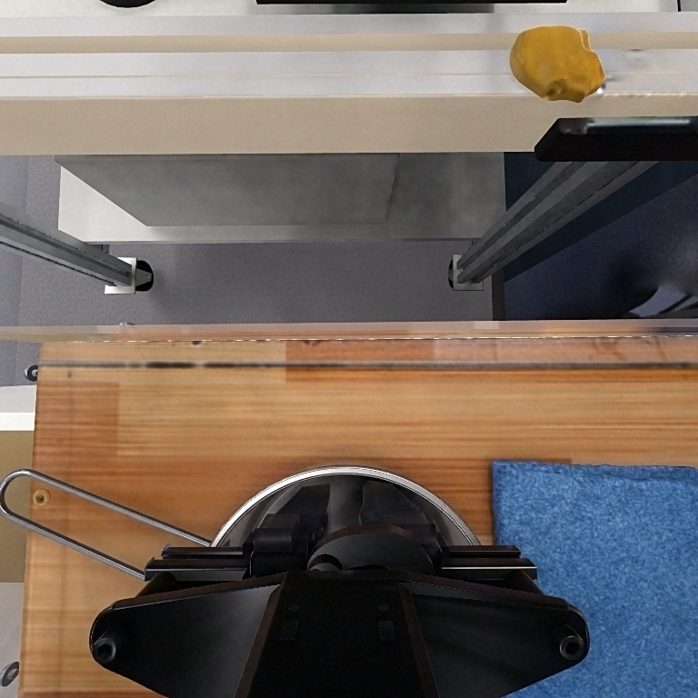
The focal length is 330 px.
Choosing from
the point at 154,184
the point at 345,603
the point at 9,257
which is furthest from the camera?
the point at 9,257

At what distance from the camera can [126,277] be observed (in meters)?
0.58

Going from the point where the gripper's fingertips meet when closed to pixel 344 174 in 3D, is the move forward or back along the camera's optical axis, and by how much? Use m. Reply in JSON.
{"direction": "forward", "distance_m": 0.230}

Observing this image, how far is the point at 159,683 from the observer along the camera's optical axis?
6.8 centimetres

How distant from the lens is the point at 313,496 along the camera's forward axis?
121mm

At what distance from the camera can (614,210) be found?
0.37 m

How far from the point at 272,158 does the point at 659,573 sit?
39.9cm

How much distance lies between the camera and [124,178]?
36.7 centimetres

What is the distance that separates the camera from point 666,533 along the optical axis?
0.13m

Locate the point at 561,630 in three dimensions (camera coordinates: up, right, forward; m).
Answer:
(-0.057, 0.043, 0.068)

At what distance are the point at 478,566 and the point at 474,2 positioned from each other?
22.4 centimetres

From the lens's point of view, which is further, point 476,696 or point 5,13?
point 5,13

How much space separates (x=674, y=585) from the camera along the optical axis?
13.0 cm

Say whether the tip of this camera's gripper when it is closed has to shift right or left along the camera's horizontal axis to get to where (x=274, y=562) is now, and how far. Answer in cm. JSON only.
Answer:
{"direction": "left", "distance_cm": 1.8}

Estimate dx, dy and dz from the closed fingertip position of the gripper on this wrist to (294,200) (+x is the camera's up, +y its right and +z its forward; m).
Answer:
(0.248, -0.068, 0.283)

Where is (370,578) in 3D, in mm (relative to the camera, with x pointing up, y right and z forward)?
(-48, 4, 69)

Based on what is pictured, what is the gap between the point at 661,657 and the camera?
0.13 meters

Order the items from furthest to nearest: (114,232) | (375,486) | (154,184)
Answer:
(114,232) → (154,184) → (375,486)

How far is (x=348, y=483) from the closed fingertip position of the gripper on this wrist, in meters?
0.008

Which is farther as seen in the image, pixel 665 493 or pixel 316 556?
pixel 665 493

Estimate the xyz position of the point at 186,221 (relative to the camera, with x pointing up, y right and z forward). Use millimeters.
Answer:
(181, -229, 473)

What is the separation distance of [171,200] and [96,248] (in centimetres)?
19.8

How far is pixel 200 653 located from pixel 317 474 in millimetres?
49

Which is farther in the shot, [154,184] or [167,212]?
[167,212]

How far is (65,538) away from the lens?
0.11 metres

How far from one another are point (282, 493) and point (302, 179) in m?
0.34

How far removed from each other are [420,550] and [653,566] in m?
0.12
